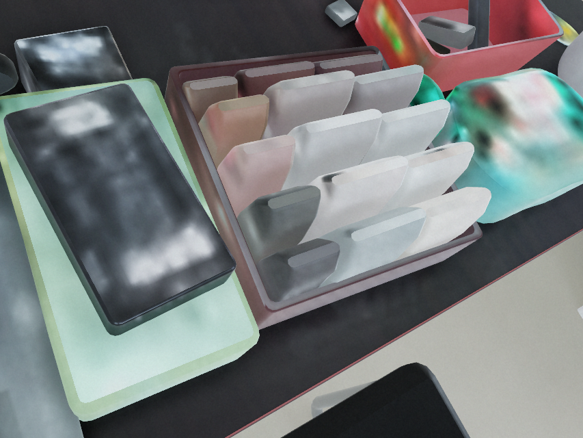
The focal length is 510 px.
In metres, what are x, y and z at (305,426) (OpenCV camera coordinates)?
(0.014, 0.210, 0.513)

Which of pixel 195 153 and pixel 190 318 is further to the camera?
pixel 195 153

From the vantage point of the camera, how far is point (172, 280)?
0.208 metres

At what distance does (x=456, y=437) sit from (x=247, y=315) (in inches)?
16.05

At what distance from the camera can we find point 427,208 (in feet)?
0.841

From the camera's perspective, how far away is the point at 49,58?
0.870 ft

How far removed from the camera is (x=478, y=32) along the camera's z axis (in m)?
0.404

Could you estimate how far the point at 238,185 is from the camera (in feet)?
0.792

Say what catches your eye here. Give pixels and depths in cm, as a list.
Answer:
- black flat case [119,240]: 20.8 cm

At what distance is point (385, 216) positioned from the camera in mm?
242

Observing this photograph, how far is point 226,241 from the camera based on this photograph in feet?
0.855

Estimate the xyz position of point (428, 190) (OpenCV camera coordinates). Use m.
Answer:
(0.077, -0.016, 0.284)

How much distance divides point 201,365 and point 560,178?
0.257 m

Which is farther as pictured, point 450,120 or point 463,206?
point 450,120

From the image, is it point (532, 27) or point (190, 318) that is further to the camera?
point (532, 27)

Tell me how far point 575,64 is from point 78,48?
39.2cm

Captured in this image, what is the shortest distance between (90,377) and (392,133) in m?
0.185

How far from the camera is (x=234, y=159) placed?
23.7 centimetres
